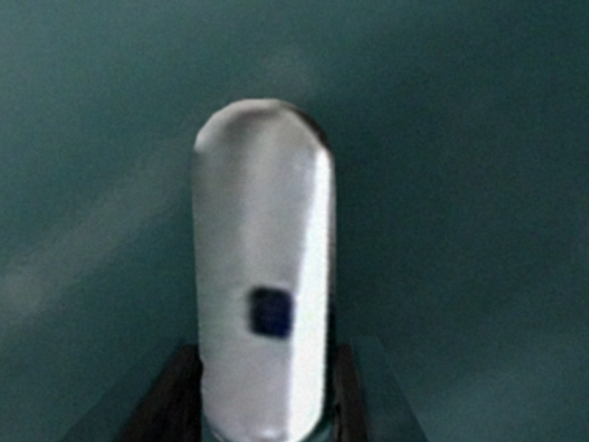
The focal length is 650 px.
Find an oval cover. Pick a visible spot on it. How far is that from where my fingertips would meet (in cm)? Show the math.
Where the fingertips would meet: at (268, 413), depth ≈ 9.8 cm
Oval cover: at (262, 289), depth ≈ 9.0 cm
Forward = object depth - fingertip depth = 9.0 - 9.8 = -0.8 cm
Right of the fingertips ≈ 0.0 cm
Down from the fingertips ≈ -2.0 cm
Total distance = √(forward² + right² + down²) = √((-0.8)² + 0.0² + (-2.0)²) = 2.2 cm
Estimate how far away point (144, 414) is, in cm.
7.1
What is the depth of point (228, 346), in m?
0.093
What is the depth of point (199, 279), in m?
0.093
